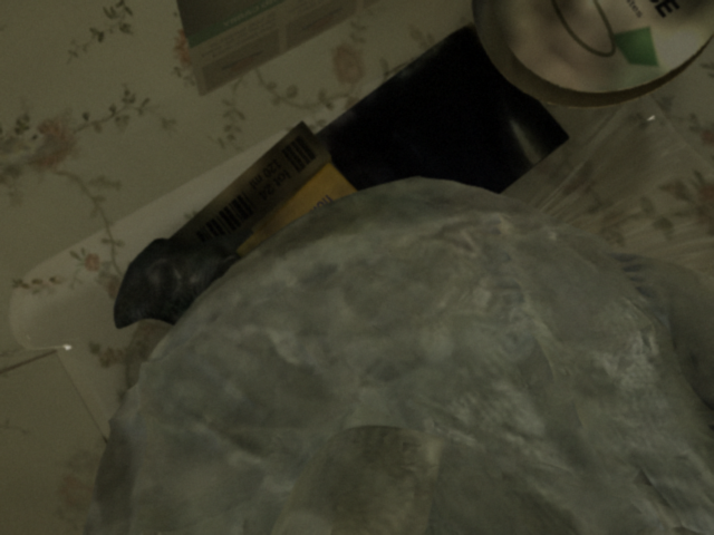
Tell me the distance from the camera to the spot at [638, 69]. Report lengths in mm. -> 415
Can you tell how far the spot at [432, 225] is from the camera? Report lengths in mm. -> 374
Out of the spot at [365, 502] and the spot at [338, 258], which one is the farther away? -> spot at [338, 258]
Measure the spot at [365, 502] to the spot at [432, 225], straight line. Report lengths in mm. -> 201
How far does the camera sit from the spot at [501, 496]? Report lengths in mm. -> 256
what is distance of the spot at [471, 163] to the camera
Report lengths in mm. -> 514
